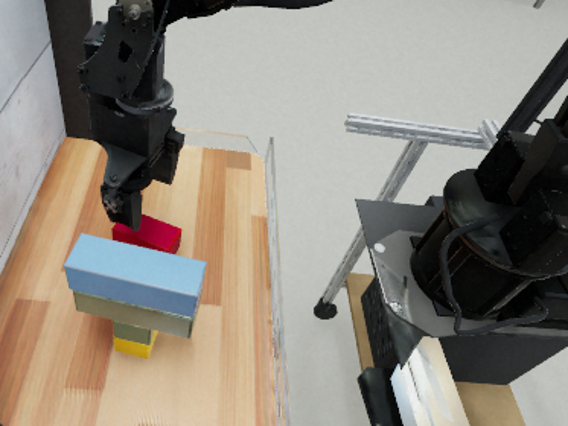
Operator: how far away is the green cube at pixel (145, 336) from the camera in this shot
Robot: 13.0 inches
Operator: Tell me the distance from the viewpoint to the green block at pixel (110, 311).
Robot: 12.1 inches
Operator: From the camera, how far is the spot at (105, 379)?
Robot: 13.4 inches
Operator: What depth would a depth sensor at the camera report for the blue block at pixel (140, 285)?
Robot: 11.0 inches
